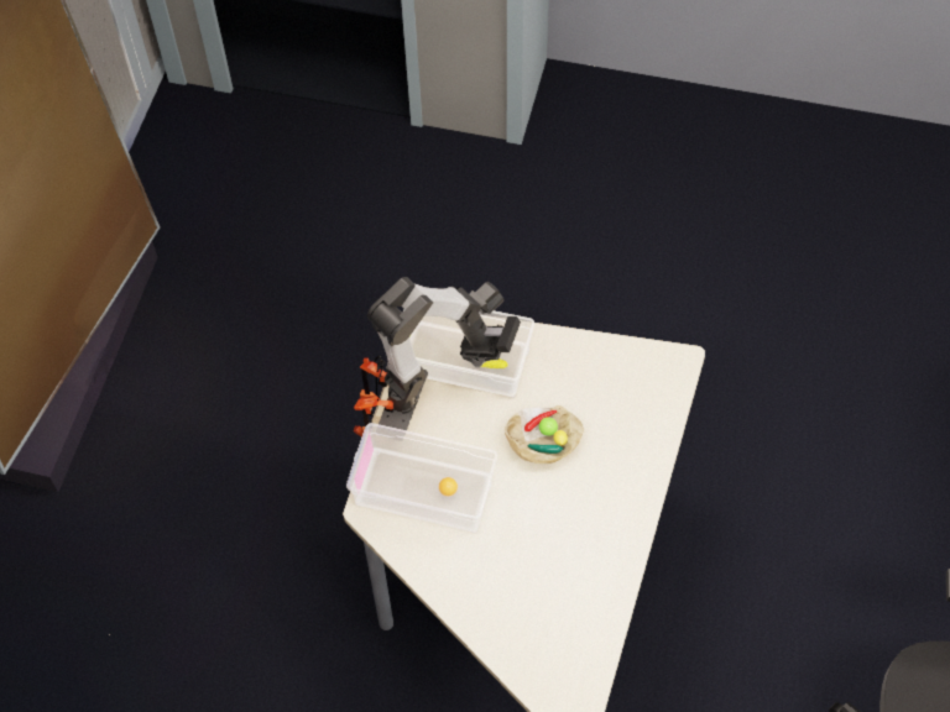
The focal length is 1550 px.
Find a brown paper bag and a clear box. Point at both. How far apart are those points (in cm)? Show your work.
Brown paper bag: pixel (520, 418), depth ≈ 370.9 cm
Clear box: pixel (403, 470), depth ≈ 368.4 cm
Gap in the image plane ≈ 30.5 cm
Depth gap = 370.9 − 368.4 = 2.5 cm
Straight-line distance = √(gap in the image plane² + depth gap²) = √(30.5² + 2.5²) = 30.6 cm
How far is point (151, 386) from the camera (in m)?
4.694
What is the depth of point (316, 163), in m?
5.105
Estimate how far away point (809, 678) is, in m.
4.125
